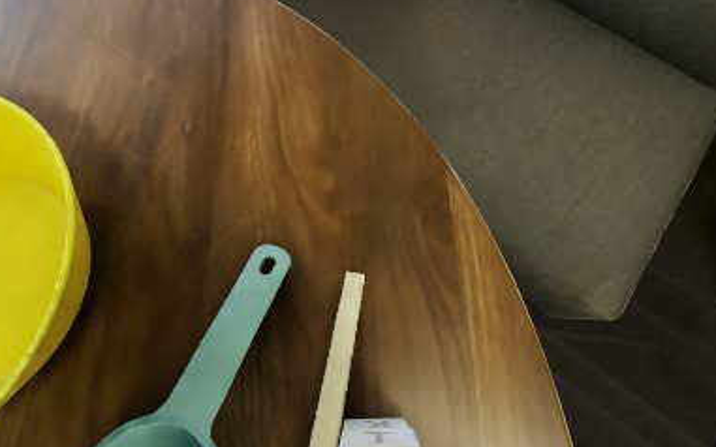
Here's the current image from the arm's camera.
Tell me which of point (140,337) and point (570,241) sits nearer to the lens.
Point (140,337).
Please compare point (671,393) and point (121,252) and say which is nearer to the camera.
Point (121,252).
Distance of point (106,410) from the lens?
237 millimetres.
Looking at this photo, what's the depth of point (628,416)?
1209 millimetres.
Give me the range from the camera to point (574,173).
936 millimetres.
